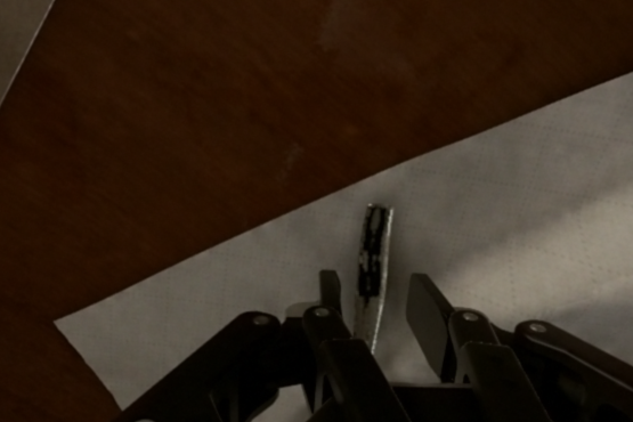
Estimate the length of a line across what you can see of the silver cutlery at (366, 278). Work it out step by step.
Physical size ≈ 1.4 cm
Edge pixels: (355, 277), (386, 280)
Apparent size = sqrt((386 - 355)^2 + (280 - 277)^2) = 31 px
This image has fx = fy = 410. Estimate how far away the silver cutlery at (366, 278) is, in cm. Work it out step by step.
Distance from the camera = focal length * physical size / apparent size = 410 * 1.4 / 31 = 18.5 cm
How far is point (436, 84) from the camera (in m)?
0.170
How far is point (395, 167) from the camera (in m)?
0.179
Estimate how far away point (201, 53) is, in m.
0.163
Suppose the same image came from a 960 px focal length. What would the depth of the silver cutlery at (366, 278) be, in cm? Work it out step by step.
Distance from the camera = focal length * physical size / apparent size = 960 * 1.4 / 31 = 43.4 cm
